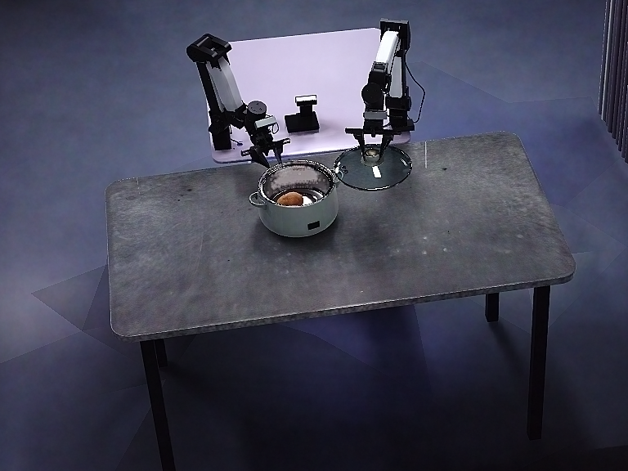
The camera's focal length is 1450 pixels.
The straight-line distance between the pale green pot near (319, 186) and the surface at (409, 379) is 2.8 ft.
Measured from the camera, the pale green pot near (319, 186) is 14.8 ft away.
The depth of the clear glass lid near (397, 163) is 14.3 ft.
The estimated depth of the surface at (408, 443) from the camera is 15.6 ft.
